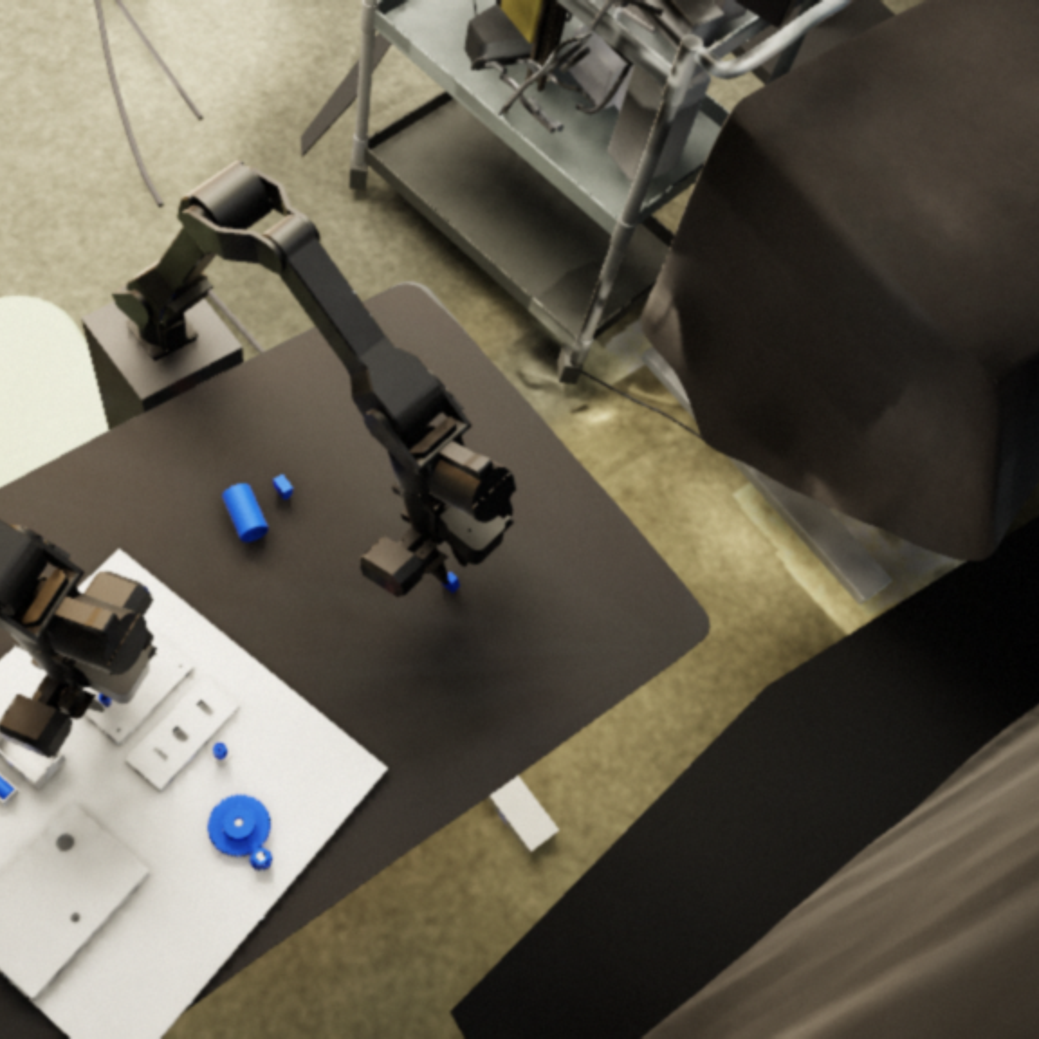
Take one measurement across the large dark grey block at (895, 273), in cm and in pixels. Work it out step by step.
Real span ≈ 84.6 cm
Opposite edges: (895, 16), (895, 535)
Span in the image = 535 - 16 = 519 px
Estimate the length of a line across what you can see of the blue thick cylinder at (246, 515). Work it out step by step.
Real span ≈ 6.6 cm
Opposite edges: (233, 485), (256, 538)
Span in the image = √((256 - 233)² + (538 - 485)²) = 58 px
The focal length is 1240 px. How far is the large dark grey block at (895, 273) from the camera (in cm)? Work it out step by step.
Depth = focal length × real span / span in the image = 1240 × 84.6 / 519 = 202.1 cm
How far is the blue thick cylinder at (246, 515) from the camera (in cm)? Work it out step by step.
Depth = focal length × real span / span in the image = 1240 × 6.6 / 58 = 141.1 cm
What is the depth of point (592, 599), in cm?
142.1
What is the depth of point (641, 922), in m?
2.08
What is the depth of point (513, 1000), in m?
2.00
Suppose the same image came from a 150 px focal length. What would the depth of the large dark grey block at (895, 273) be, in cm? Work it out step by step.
Depth = focal length × real span / span in the image = 150 × 84.6 / 519 = 24.5 cm
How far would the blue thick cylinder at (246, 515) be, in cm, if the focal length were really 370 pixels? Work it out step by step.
Depth = focal length × real span / span in the image = 370 × 6.6 / 58 = 42.1 cm
